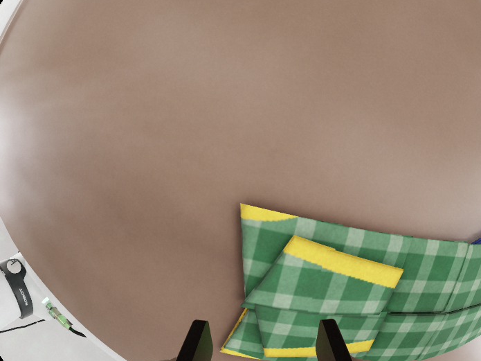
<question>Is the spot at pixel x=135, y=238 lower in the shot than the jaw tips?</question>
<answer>no</answer>
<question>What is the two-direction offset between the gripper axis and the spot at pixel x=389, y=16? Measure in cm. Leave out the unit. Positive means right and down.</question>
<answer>+12.1, -22.1</answer>
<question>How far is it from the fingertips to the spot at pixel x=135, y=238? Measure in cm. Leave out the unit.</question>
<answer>14.6</answer>
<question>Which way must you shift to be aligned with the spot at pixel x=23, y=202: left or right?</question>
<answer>left</answer>
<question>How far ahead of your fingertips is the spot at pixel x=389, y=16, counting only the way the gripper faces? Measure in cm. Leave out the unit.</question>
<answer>8.5</answer>
